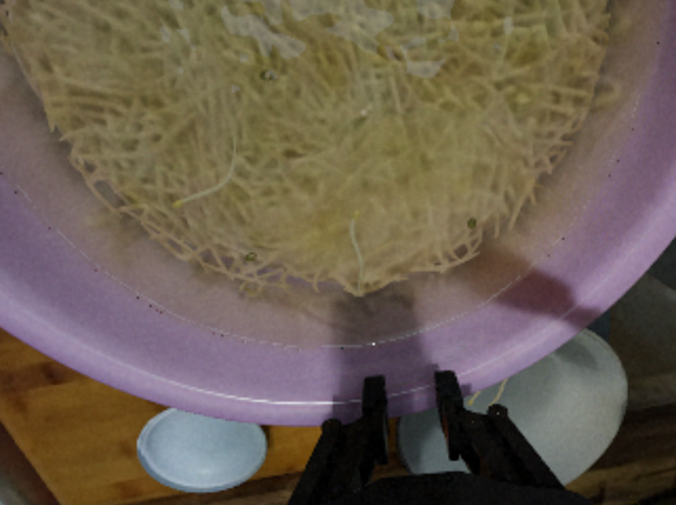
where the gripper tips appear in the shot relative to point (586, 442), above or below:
above
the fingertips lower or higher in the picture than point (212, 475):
higher
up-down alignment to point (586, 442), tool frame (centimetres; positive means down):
13.9
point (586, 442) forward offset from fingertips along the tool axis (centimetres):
8.7
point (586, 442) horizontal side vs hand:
right
